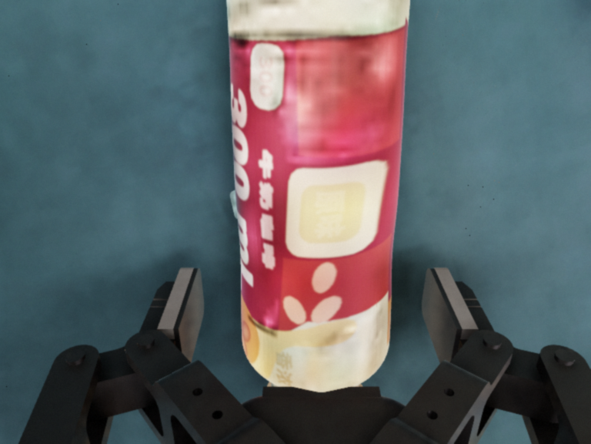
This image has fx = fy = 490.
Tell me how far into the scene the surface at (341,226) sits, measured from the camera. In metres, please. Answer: Somewhere near 0.145 m.
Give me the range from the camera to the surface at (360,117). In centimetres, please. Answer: Maybe 13.7 cm.
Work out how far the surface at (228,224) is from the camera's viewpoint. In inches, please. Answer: Roughly 8.0 in from the viewpoint.
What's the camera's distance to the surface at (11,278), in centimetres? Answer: I'd say 21.1 cm.
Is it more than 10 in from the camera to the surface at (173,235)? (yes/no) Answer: no
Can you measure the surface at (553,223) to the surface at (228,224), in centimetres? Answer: 13.5 cm
